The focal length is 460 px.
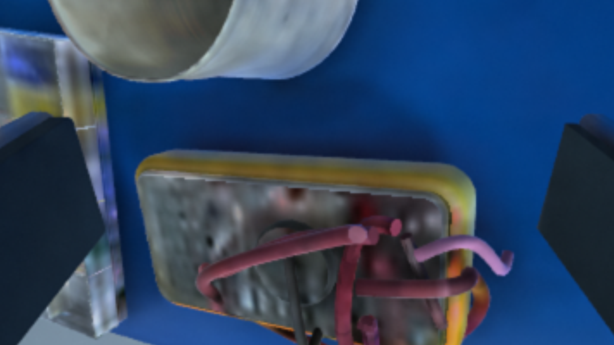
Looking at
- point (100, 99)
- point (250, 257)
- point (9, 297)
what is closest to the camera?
point (9, 297)

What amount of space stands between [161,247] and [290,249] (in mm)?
102

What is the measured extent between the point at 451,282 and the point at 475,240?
0.018 metres

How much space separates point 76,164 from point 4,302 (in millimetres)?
25

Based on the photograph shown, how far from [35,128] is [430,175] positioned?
0.455 feet

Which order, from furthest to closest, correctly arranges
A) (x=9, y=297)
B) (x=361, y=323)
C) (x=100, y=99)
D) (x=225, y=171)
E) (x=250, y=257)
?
1. (x=100, y=99)
2. (x=225, y=171)
3. (x=250, y=257)
4. (x=361, y=323)
5. (x=9, y=297)

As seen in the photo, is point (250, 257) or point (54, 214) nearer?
point (54, 214)

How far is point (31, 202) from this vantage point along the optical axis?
0.218 ft

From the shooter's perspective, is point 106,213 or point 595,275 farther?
point 106,213

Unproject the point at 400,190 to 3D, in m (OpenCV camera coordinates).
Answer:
(0.037, 0.008, 0.180)

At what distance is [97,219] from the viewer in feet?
0.274

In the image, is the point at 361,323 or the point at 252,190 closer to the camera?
the point at 361,323

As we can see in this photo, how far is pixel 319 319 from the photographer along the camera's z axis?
0.213 meters

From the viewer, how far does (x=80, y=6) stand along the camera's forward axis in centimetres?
17.6

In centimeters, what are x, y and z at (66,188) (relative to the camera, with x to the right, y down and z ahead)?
(-3.7, 0.3, 7.5)

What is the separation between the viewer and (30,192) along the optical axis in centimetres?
6.6

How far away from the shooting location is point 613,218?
0.059 meters

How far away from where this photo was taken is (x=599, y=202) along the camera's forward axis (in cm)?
6.2

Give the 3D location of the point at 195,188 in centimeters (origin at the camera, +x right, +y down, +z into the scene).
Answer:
(-5.3, 0.9, 22.8)

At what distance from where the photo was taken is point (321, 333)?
0.702 ft

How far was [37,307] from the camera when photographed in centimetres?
6.6

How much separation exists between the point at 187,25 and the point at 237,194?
0.077 m

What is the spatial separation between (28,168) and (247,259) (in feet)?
0.441
